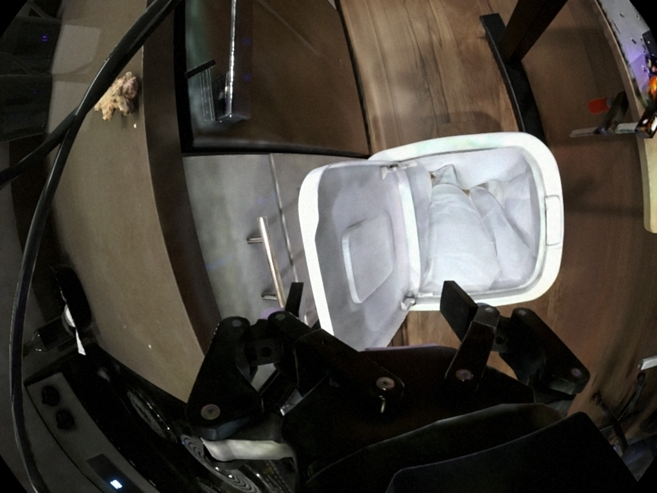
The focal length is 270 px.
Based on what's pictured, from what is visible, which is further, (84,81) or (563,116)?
(563,116)

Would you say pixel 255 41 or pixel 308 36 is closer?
pixel 255 41

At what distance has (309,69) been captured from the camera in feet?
1.63

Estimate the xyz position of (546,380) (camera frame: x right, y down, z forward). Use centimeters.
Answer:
(7.8, 4.8, 6.5)

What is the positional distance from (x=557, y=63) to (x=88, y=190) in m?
1.40

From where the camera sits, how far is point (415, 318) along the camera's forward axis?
1.11 meters

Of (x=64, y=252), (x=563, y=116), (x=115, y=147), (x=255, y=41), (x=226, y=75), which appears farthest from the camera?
(x=563, y=116)

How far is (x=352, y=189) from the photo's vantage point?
13.67 inches

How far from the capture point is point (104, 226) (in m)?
0.25

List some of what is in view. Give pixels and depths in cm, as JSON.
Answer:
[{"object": "white trash can", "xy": [486, 223], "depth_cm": 60.2}]

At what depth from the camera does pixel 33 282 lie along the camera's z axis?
0.37 metres

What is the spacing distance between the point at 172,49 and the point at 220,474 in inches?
26.46

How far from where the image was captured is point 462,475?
2.3 cm

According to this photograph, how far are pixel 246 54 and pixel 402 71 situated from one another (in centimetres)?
83.2

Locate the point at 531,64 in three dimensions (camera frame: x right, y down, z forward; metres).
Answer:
(0.767, -0.687, 0.637)

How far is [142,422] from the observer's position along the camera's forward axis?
52.2 centimetres

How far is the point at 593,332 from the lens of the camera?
2.556 feet

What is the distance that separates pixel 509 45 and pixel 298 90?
2.287 feet
